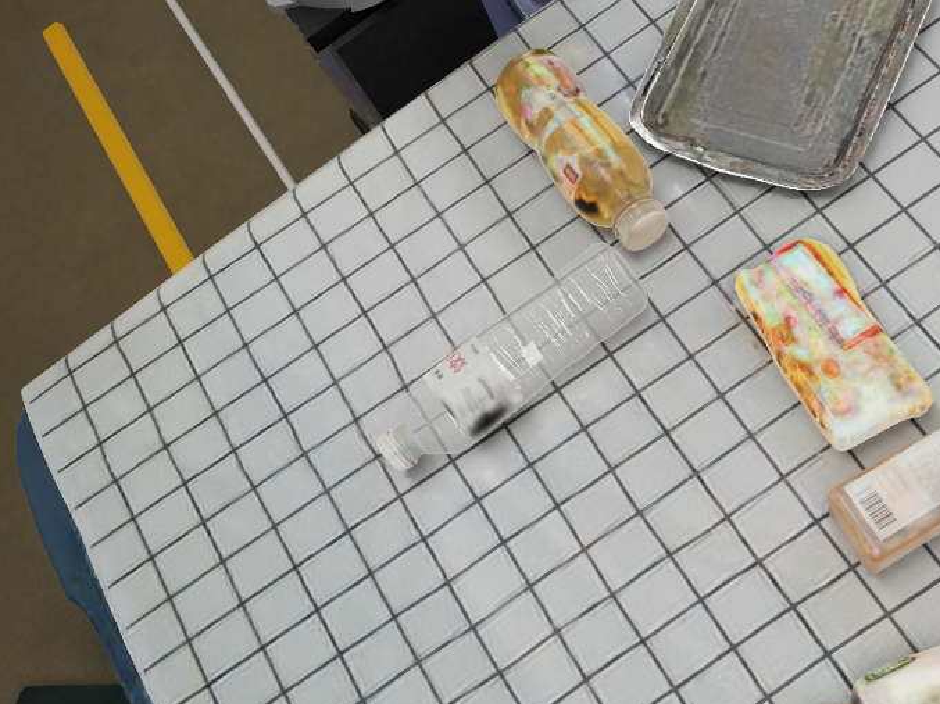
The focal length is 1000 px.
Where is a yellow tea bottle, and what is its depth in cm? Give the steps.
Position in the image: (554, 117)
Edges: (542, 163), (604, 112)
Apparent size = sqrt((604 - 542)**2 + (163 - 112)**2) = 80 px
True size ~ 6.0 cm
Distance from the camera = focal length * true size / apparent size = 1000 * 6.0 / 80 = 75.0 cm
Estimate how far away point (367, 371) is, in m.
0.783
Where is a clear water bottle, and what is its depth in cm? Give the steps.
Position in the image: (496, 378)
Edges: (397, 449), (631, 268)
Apparent size = sqrt((631 - 397)**2 + (449 - 268)**2) = 296 px
True size ~ 20.8 cm
Distance from the camera = focal length * true size / apparent size = 1000 * 20.8 / 296 = 70.3 cm
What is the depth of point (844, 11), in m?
0.793
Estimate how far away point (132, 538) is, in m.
0.778
